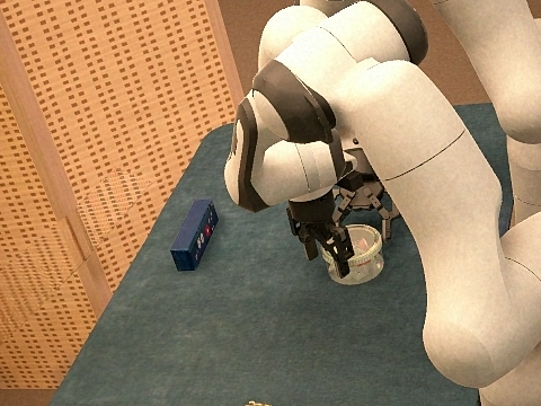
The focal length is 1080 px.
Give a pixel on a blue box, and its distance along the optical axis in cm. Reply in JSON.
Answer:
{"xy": [204, 214], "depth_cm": 206.6}

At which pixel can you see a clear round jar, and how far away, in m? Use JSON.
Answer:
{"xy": [357, 273], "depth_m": 1.848}

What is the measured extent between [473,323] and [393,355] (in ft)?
1.880

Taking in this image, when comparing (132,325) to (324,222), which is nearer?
(324,222)

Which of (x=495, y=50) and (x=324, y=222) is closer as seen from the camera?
(x=495, y=50)

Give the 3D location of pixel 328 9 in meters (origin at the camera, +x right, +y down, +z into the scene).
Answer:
(0.091, -0.305, 1.700)

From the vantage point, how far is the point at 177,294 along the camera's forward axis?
1959mm

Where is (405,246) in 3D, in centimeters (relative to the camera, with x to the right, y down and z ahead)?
(24.0, 7.7, 192.0)

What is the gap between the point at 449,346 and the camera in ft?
3.741

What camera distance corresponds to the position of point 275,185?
5.211 ft

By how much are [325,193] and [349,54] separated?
54.6 centimetres

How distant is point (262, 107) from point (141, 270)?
35.33 inches

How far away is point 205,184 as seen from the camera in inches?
88.90

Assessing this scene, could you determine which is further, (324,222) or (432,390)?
(324,222)

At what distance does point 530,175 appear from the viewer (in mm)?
1649

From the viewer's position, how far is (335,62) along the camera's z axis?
1.196 m

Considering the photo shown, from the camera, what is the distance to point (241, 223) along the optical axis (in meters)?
2.103

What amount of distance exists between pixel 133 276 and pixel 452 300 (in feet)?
3.278

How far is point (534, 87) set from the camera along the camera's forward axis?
1.499 meters
